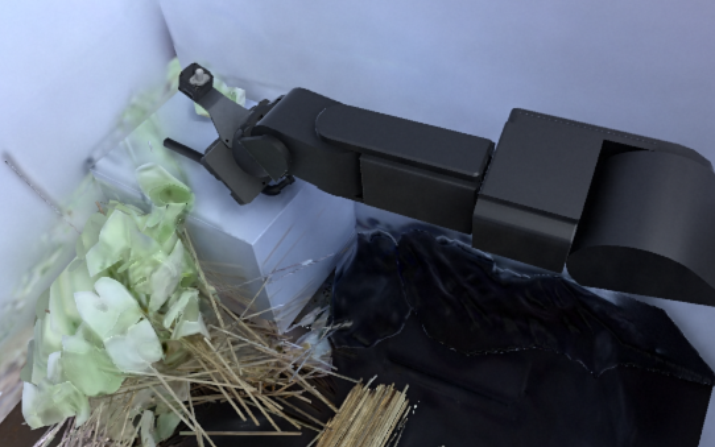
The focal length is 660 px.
closer to camera: the spot at (x=277, y=208) or the black bag located at (x=371, y=263)? The spot at (x=277, y=208)
the depth at the spot at (x=553, y=344)? (in inches) 32.7 inches
Find the distance between the spot at (x=661, y=377) and the black bag located at (x=371, y=263). (in inches) 15.1 inches
In this picture, how far from the camera is the spot at (x=661, y=377)? (in inches) 31.6 inches
